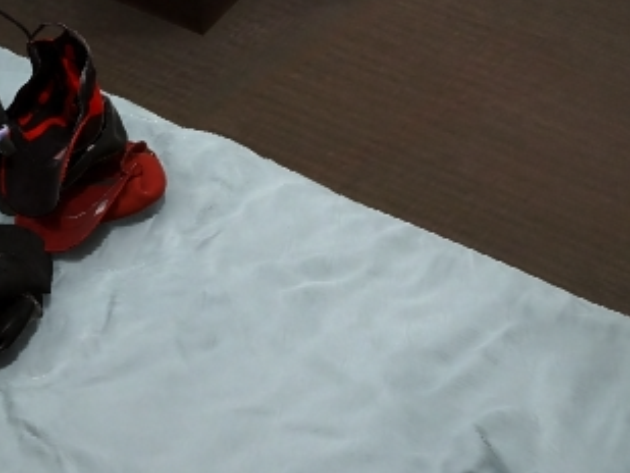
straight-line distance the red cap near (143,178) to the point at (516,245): 1.4 meters
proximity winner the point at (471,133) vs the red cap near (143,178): The red cap near (143,178)
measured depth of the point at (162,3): 6.4 meters
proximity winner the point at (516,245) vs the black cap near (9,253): The black cap near (9,253)
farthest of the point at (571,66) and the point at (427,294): The point at (571,66)
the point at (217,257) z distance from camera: 4.7 meters
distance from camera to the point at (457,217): 6.0 meters
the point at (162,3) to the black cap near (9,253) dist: 1.9 meters
